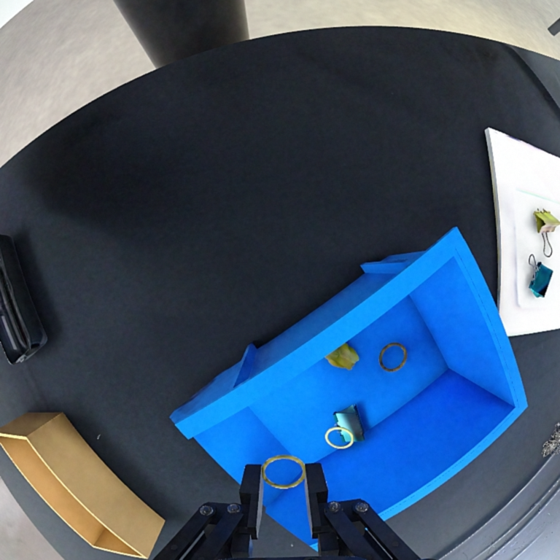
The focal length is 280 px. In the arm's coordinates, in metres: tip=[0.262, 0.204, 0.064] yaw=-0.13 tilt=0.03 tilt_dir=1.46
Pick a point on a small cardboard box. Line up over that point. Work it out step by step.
Small cardboard box: at (74, 485)
Where the gripper would land: (282, 409)
Gap right in the image ≈ -0.166 m
Gap up in the image ≈ -0.074 m
Image right, in the arm's axes = (cos(yaw), sin(yaw)) = (cos(-0.13), sin(-0.13)) = (0.992, -0.130)
Image up, in the arm's axes = (-sin(yaw), cos(yaw)) = (0.130, 0.992)
Move = gap right · image right + gap up · image up = -0.166 · (0.992, -0.130) + (-0.074) · (0.130, 0.992) = (-0.174, -0.052) m
Target = tip + move = (0.262, 0.204) + (-0.174, -0.052) = (0.088, 0.152) m
Distance to move = √((-0.174)² + (-0.052)²) = 0.182 m
Lined up already (within 0.02 m)? 0.182 ≥ 0.02, so no
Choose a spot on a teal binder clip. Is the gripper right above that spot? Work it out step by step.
Teal binder clip: at (539, 286)
Where the gripper would land: (282, 409)
Gap right in the image ≈ 0.214 m
Gap up in the image ≈ 0.081 m
Image right, in the arm's axes = (cos(yaw), sin(yaw)) = (cos(-0.13), sin(-0.13)) = (0.992, -0.130)
Image up, in the arm's axes = (-sin(yaw), cos(yaw)) = (0.130, 0.992)
Move = gap right · image right + gap up · image up = 0.214 · (0.992, -0.130) + 0.081 · (0.130, 0.992) = (0.223, 0.053) m
Target = tip + move = (0.262, 0.204) + (0.223, 0.053) = (0.485, 0.257) m
Distance to move = √(0.223² + 0.053²) = 0.229 m
Lined up (within 0.02 m)? 0.229 ≥ 0.02, so no
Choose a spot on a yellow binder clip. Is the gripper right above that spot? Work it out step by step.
Yellow binder clip: at (550, 224)
Where the gripper would land: (282, 409)
Gap right in the image ≈ 0.226 m
Gap up in the image ≈ 0.134 m
Image right, in the arm's axes = (cos(yaw), sin(yaw)) = (cos(-0.13), sin(-0.13)) = (0.992, -0.130)
Image up, in the arm's axes = (-sin(yaw), cos(yaw)) = (0.130, 0.992)
Move = gap right · image right + gap up · image up = 0.226 · (0.992, -0.130) + 0.134 · (0.130, 0.992) = (0.242, 0.104) m
Target = tip + move = (0.262, 0.204) + (0.242, 0.104) = (0.504, 0.308) m
Distance to move = √(0.242² + 0.104²) = 0.263 m
Lined up (within 0.02 m)? 0.263 ≥ 0.02, so no
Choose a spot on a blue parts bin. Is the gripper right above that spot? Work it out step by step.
Blue parts bin: at (448, 292)
Where the gripper would land: (282, 409)
Gap right in the image ≈ 0.081 m
Gap up in the image ≈ 0.083 m
Image right, in the arm's axes = (cos(yaw), sin(yaw)) = (cos(-0.13), sin(-0.13)) = (0.992, -0.130)
Image up, in the arm's axes = (-sin(yaw), cos(yaw)) = (0.130, 0.992)
Move = gap right · image right + gap up · image up = 0.081 · (0.992, -0.130) + 0.083 · (0.130, 0.992) = (0.091, 0.072) m
Target = tip + move = (0.262, 0.204) + (0.091, 0.072) = (0.353, 0.276) m
Distance to move = √(0.091² + 0.072²) = 0.116 m
Lined up (within 0.02 m)? 0.116 ≥ 0.02, so no
